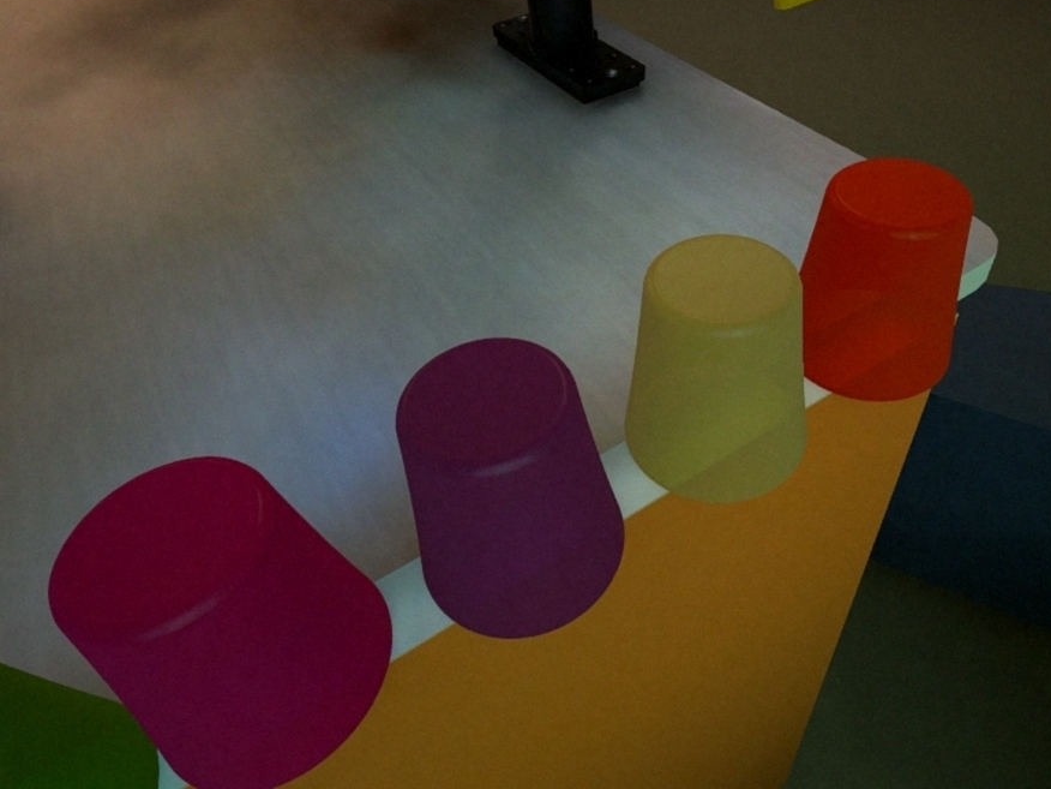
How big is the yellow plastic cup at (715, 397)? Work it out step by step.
Actual span ≈ 10.4 cm
Edges: (715, 234), (715, 502)
Apparent span = 502 - 234 = 268 px
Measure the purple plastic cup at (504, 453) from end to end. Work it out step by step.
Actual span ≈ 10.4 cm
Edges: (483, 338), (539, 635)
Apparent span = sqrt((539 - 483)^2 + (635 - 338)^2) = 302 px
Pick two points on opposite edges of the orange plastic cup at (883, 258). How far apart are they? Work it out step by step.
Actual span ≈ 10.4 cm
Edges: (861, 399), (899, 158)
Apparent span = sqrt((899 - 861)^2 + (399 - 158)^2) = 244 px
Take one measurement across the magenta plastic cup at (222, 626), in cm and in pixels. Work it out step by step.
Actual span ≈ 10.2 cm
Edges: (99, 503), (340, 744)
Apparent span = sqrt((340 - 99)^2 + (744 - 503)^2) = 341 px
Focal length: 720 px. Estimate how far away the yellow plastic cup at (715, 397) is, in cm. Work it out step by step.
Depth = focal length * actual span / apparent span = 720 * 10.4 / 268 = 27.9 cm
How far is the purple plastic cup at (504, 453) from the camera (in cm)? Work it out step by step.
Depth = focal length * actual span / apparent span = 720 * 10.4 / 302 = 24.8 cm
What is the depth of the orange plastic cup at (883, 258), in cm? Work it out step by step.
Depth = focal length * actual span / apparent span = 720 * 10.4 / 244 = 30.7 cm
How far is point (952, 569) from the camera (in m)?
1.036
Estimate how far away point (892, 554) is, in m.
1.079
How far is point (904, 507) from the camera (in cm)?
99.9
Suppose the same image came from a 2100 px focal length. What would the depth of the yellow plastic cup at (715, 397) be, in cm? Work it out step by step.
Depth = focal length * actual span / apparent span = 2100 * 10.4 / 268 = 81.5 cm
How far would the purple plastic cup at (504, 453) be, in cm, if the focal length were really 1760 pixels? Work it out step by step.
Depth = focal length * actual span / apparent span = 1760 * 10.4 / 302 = 60.6 cm
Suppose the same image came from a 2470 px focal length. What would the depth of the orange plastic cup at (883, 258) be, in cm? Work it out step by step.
Depth = focal length * actual span / apparent span = 2470 * 10.4 / 244 = 105.3 cm
